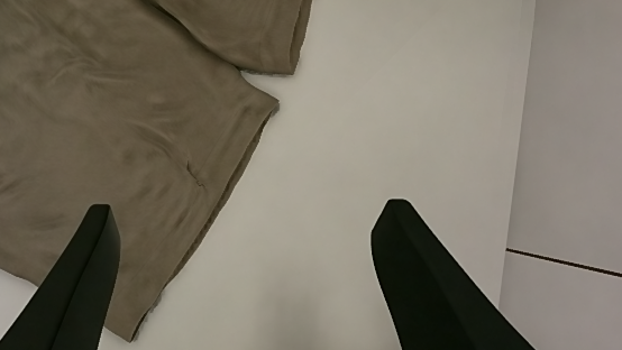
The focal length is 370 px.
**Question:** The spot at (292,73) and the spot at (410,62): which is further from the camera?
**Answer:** spot at (410,62)

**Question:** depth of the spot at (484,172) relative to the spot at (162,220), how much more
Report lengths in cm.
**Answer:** 14.4

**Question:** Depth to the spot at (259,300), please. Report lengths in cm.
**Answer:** 33.9

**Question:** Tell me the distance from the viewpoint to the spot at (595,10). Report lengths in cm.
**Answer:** 41.9

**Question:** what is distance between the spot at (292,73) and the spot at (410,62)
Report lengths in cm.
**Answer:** 13.3

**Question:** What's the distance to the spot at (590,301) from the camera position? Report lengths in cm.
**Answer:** 39.2

